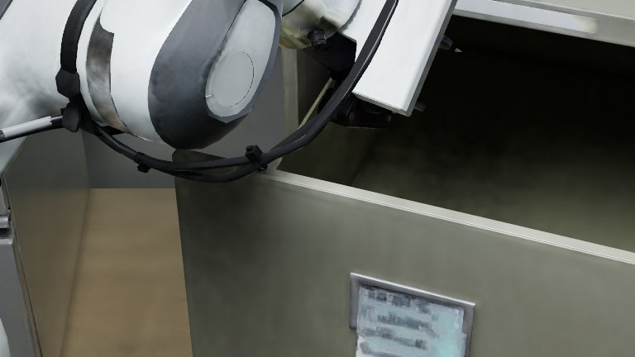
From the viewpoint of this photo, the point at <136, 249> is 186.1 cm away.
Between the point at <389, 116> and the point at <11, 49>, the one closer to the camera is the point at <11, 49>.
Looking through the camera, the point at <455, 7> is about 96.1 cm away.
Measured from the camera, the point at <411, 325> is 84.1 cm away.
